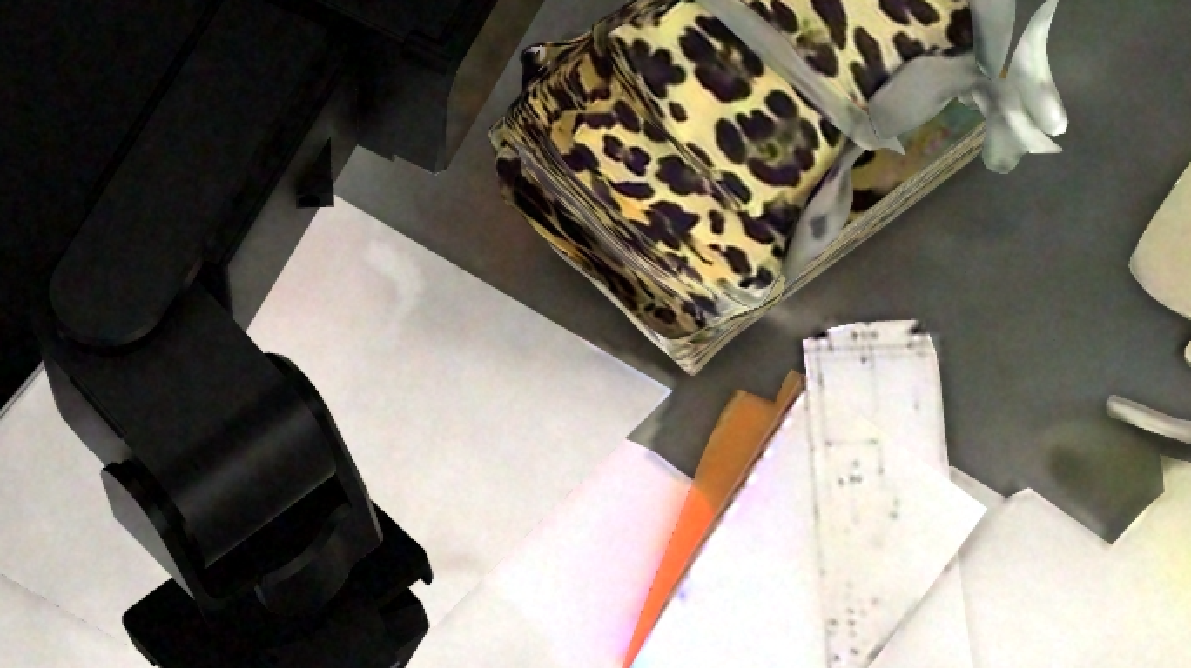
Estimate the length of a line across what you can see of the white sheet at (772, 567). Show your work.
True span ≈ 9.8 cm
Edge pixels: (708, 522), (884, 647)
Span in pixels = sqrt((884 - 708)^2 + (647 - 522)^2) = 216 px
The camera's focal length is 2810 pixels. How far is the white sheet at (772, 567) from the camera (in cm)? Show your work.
Depth = focal length * true span / span in pixels = 2810 * 9.8 / 216 = 127.5 cm
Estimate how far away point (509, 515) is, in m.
1.281
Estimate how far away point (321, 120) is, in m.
1.004
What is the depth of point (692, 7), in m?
1.173
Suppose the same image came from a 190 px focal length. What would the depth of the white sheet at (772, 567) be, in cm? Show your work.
Depth = focal length * true span / span in pixels = 190 * 9.8 / 216 = 8.6 cm
